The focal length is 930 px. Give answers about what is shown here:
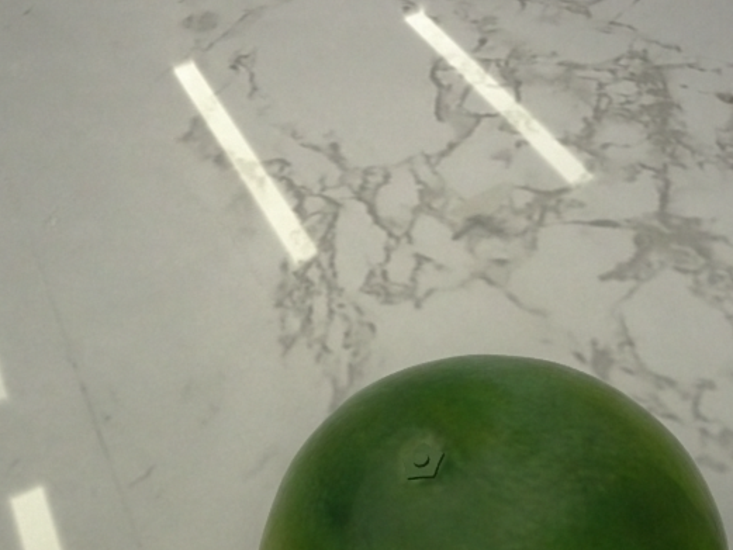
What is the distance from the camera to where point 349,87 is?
29.7cm

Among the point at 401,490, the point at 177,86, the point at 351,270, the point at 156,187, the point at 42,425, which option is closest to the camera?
the point at 401,490

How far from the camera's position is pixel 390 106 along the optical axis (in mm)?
289

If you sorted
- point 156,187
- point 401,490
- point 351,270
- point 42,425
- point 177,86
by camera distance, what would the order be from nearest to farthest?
1. point 401,490
2. point 42,425
3. point 351,270
4. point 156,187
5. point 177,86

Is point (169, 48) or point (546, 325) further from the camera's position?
point (169, 48)

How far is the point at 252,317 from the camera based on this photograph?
23.5 centimetres

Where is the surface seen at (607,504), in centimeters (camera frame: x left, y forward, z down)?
(-3.2, 12.3, 3.1)

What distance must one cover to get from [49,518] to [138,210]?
9.7 cm

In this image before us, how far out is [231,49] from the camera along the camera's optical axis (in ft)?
1.037

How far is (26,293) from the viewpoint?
24.7cm

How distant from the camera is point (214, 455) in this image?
20.9 centimetres

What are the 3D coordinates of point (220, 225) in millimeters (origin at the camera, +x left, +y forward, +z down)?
(41, 259, -14)

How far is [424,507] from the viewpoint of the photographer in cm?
12.5

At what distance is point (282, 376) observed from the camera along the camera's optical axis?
0.728 ft

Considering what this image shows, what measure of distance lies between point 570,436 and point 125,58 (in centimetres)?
23.8

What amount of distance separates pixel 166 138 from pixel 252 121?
0.027 m

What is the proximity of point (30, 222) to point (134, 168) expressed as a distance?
34 millimetres

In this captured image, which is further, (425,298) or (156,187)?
(156,187)

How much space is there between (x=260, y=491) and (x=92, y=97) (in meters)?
0.161

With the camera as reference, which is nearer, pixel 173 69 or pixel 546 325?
pixel 546 325

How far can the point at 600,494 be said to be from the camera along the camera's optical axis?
0.124m

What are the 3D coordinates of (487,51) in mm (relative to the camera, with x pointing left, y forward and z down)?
(-39, 304, -73)

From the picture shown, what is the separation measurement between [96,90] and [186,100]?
0.032 metres
